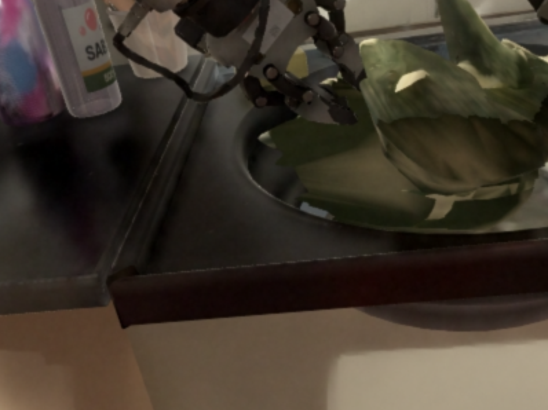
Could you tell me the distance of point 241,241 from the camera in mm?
493

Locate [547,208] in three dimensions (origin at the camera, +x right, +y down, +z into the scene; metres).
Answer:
(0.289, 0.003, 0.655)

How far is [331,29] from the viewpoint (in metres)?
0.403

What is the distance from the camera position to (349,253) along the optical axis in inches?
18.04

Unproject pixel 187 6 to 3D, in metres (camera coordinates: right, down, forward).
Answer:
(-0.053, -0.122, 0.370)

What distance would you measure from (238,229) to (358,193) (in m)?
0.120

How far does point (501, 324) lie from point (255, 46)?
0.364 meters

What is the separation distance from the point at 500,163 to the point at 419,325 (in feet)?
0.680

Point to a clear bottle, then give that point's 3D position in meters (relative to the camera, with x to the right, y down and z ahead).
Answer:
[75, 70], at (-0.226, -0.153, 0.690)

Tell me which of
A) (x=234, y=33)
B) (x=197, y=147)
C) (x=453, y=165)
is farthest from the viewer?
(x=197, y=147)

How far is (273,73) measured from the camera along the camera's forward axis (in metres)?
0.405

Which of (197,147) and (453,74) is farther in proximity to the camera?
(197,147)

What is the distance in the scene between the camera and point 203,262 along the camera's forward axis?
1.565 ft

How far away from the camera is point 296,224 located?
1.647ft

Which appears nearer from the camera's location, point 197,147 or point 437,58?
point 437,58

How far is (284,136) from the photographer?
556 millimetres

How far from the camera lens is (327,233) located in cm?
48.5

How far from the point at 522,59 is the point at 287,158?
0.219m
